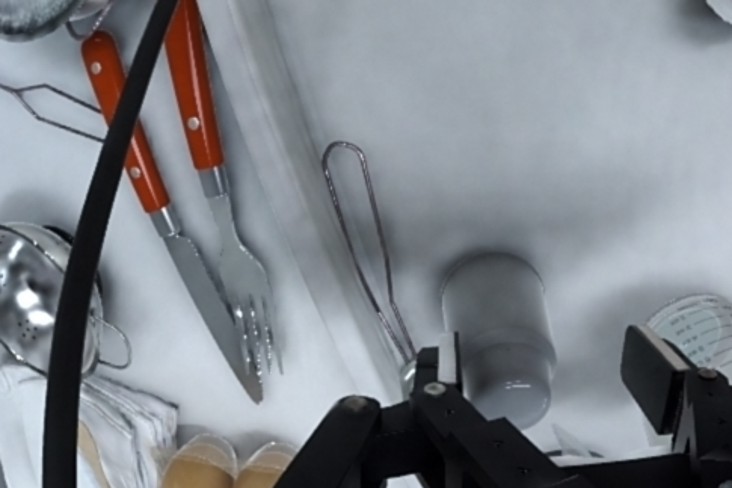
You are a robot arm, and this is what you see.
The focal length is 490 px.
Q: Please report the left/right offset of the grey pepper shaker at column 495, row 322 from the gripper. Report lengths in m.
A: My estimate is 0.016 meters left.
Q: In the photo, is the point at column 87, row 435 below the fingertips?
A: Yes.
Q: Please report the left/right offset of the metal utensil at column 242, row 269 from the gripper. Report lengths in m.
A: My estimate is 0.127 meters left.
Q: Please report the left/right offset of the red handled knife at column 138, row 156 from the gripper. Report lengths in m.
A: My estimate is 0.166 meters left.
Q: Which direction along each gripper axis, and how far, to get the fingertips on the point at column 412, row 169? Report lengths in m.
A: Move the gripper 0.046 meters left, 0.059 meters up and 0.042 meters forward.
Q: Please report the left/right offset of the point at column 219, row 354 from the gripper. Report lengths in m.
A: My estimate is 0.155 meters left.
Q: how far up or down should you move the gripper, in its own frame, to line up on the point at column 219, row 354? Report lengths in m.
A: The gripper should go 0.040 meters down.
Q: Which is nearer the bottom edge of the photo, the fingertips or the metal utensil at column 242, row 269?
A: The fingertips are nearer the bottom of the photo than the metal utensil at column 242, row 269.
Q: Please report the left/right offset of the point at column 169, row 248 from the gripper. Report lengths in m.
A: My estimate is 0.163 meters left.
